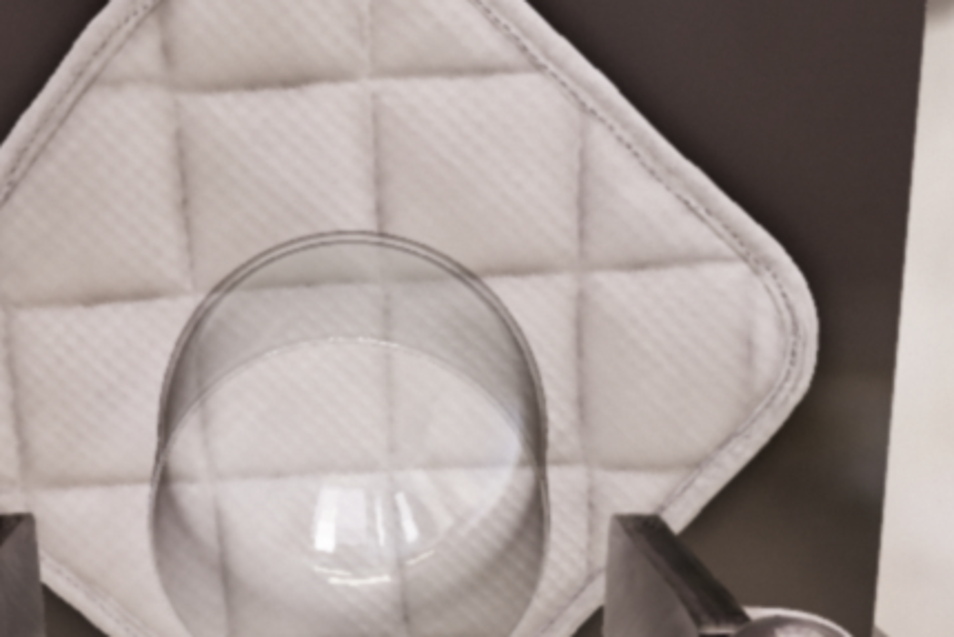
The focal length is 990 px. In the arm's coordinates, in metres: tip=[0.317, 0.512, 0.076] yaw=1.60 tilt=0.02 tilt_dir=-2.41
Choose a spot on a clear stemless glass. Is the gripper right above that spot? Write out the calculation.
Clear stemless glass: at (336, 378)
Spot straight below the gripper: (340, 390)
Offset right in the picture ≈ -0.001 m
Offset up in the picture ≈ 0.004 m
Picture right, in the arm's axes = (cos(yaw), sin(yaw)) = (cos(1.60), sin(1.60)) = (-0.029, 1.000)
Picture up, in the arm's axes = (-sin(yaw), cos(yaw)) = (-1.000, -0.029)
Move = offset right × picture right + offset up × picture up = -0.001 × (-0.029, 1.000) + 0.004 × (-1.000, -0.029) = (-0.004, -0.001) m
Target = tip + move = (0.317, 0.512) + (-0.004, -0.001) = (0.313, 0.511) m
Length of the move = √((-0.004)² + (-0.001)²) = 0.004 m
Lined up (within 0.02 m)? 0.004 < 0.02, so yes
